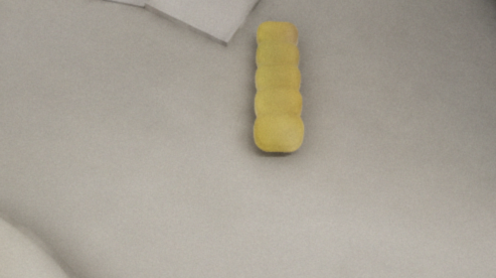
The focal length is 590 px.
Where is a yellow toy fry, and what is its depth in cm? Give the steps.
Position in the image: (280, 53)
Edge pixels: (255, 86), (299, 86)
Apparent size = 299 - 255 = 44 px
Actual size ~ 1.2 cm
Depth = focal length * actual size / apparent size = 590 * 1.2 / 44 = 16.1 cm
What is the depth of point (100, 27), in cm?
18.9
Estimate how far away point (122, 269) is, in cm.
12.5
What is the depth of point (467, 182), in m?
0.153
